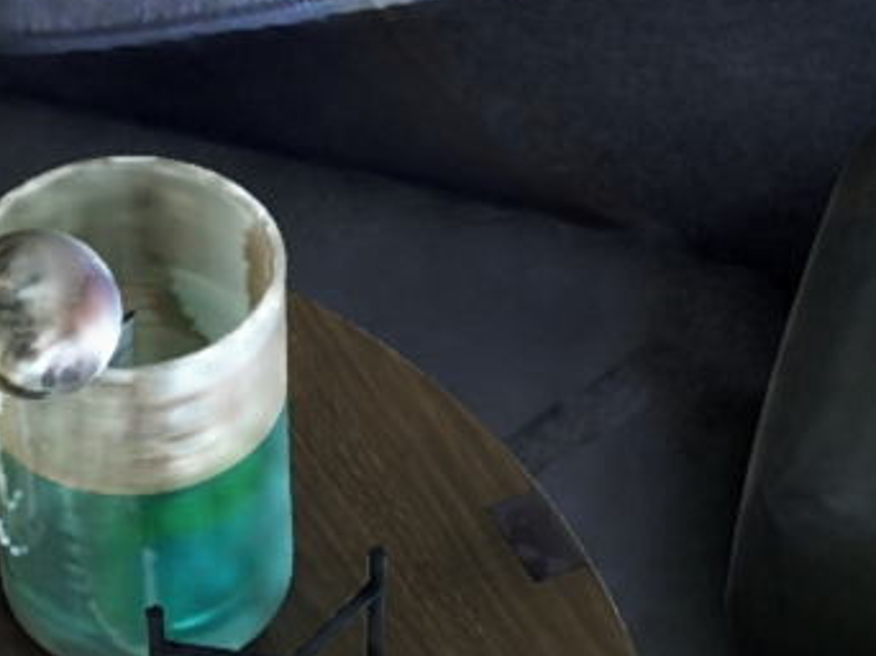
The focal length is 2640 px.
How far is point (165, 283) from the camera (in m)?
1.146
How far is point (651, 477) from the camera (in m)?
2.106
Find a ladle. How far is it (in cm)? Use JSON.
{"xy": [34, 283], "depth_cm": 93.7}
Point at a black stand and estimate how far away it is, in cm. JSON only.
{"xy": [375, 621], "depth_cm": 108.4}
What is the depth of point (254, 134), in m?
2.396
